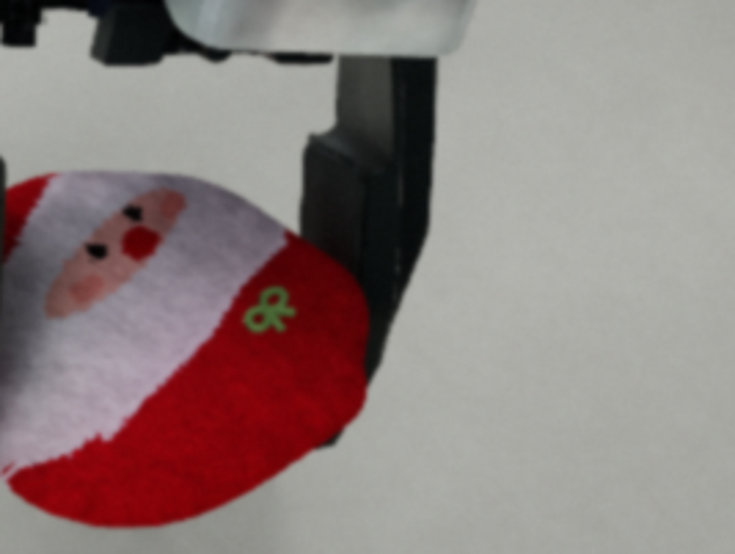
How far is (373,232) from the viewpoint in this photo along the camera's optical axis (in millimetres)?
364

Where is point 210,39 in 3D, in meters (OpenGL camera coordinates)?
(-0.020, 0.031, -0.284)

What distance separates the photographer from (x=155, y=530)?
0.427 meters

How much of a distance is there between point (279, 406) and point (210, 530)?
0.287 ft

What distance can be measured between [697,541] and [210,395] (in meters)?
0.128

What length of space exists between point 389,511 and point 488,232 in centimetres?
7.5

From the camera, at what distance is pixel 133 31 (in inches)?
12.71

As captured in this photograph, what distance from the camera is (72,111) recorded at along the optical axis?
496 mm

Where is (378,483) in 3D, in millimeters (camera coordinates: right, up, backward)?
(2, -40, -438)

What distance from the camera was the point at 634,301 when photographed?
47.1 centimetres

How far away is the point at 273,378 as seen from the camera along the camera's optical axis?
13.63 inches

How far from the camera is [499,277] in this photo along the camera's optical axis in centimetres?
47.3

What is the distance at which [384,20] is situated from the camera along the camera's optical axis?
0.290 metres

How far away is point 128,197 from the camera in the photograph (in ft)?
1.199

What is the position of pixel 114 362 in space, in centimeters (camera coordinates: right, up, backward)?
(-4.0, -1.3, -34.7)
